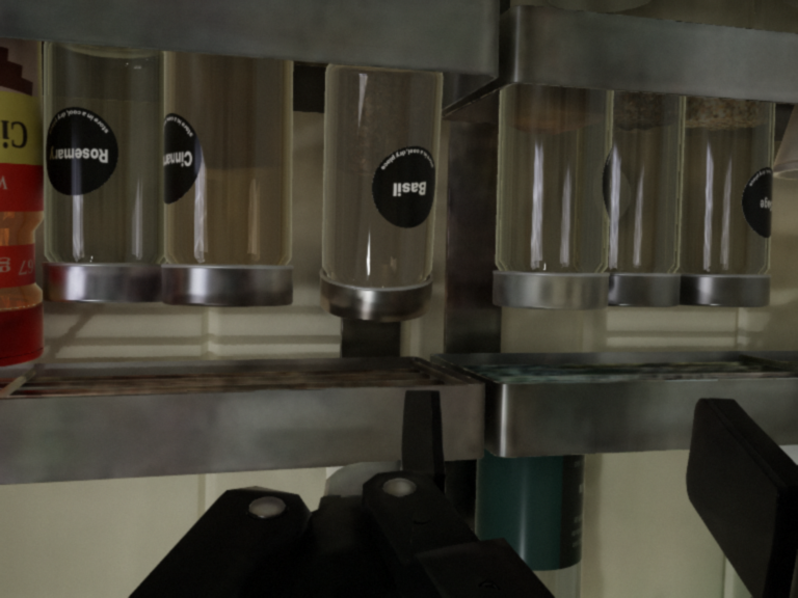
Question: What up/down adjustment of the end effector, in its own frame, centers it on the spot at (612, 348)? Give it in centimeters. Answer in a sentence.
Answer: The up/down offset of the spot at (612, 348) from the tool axis, in the gripper's frame, is 5.4 centimeters down.

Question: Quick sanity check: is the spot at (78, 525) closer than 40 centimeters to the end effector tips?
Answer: yes

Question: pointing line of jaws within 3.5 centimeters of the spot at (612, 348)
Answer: no

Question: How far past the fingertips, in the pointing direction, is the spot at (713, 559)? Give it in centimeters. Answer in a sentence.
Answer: The fingertips would come level with the spot at (713, 559) after a forward move of 19.8 centimeters.

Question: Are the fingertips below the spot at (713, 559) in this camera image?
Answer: No.

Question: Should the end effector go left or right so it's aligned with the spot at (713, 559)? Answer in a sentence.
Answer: With the gripper as reference, the spot at (713, 559) sits to the right.

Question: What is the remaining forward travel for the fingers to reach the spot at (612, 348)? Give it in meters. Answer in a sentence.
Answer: The approach-axis offset between the TCP and the spot at (612, 348) is 0.206 meters.

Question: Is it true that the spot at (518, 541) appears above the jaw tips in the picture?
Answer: No.

